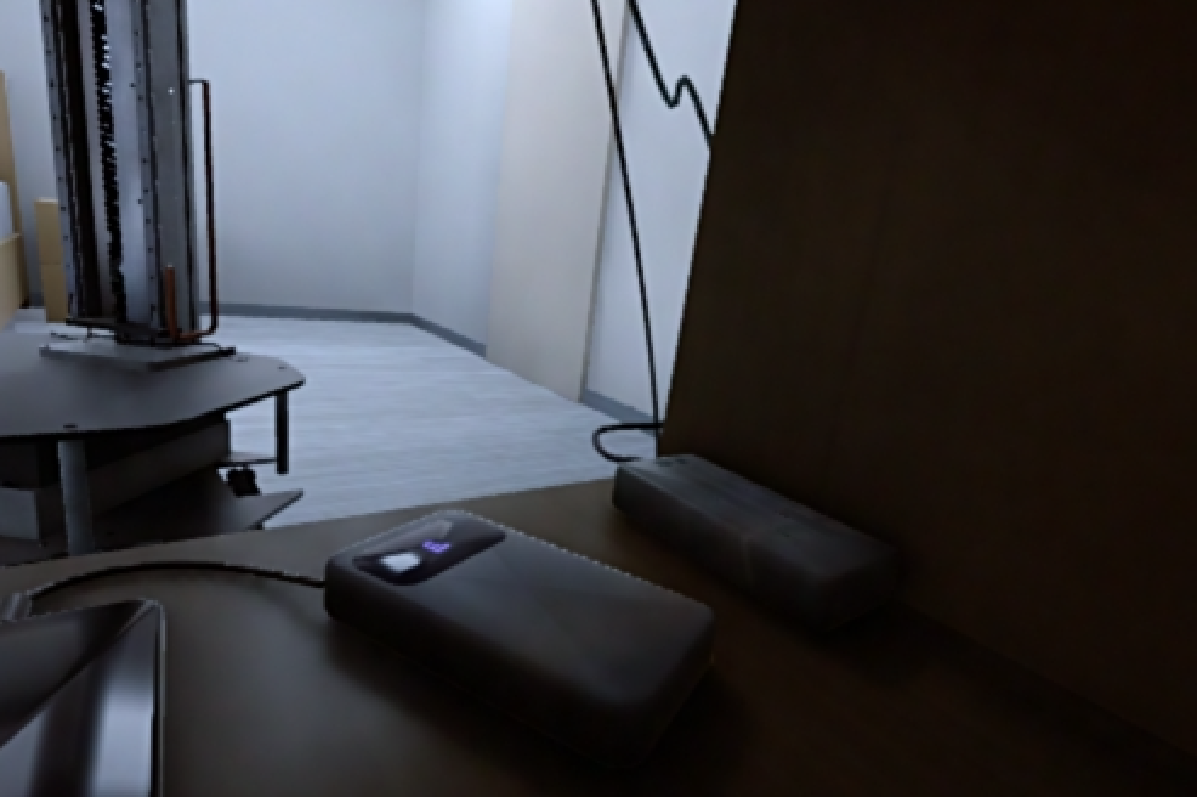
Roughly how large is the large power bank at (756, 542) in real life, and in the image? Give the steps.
Physical size: about 15.2 cm
Edges: (615, 471), (882, 605)
Apparent size = sqrt((882 - 615)^2 + (605 - 471)^2) = 299 px
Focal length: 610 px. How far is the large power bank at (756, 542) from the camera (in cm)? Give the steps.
Distance from the camera = focal length * physical size / apparent size = 610 * 15.2 / 299 = 31.0 cm
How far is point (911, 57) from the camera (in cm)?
28.0
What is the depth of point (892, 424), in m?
0.30
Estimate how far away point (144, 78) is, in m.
0.83
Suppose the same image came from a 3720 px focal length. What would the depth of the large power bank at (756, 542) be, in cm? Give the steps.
Distance from the camera = focal length * physical size / apparent size = 3720 * 15.2 / 299 = 189.1 cm
